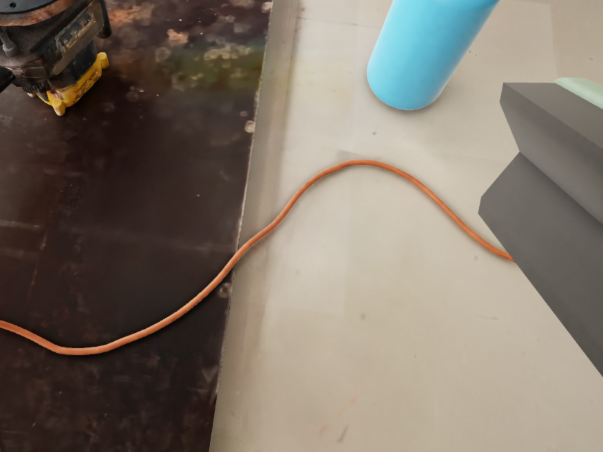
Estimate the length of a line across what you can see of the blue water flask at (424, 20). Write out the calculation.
Physical size ~ 10.8 cm
Endpoints: (390, 6), (473, 41)
Apparent size = sqrt((473 - 390)**2 + (41 - 6)**2) = 90 px
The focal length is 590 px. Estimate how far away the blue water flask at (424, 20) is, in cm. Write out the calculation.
Distance from the camera = focal length * physical size / apparent size = 590 * 10.8 / 90 = 70.8 cm
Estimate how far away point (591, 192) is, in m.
0.067
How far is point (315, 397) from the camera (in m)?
0.701
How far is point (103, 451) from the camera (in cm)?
64.8
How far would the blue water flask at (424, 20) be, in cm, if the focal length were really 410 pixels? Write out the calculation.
Distance from the camera = focal length * physical size / apparent size = 410 * 10.8 / 90 = 49.2 cm
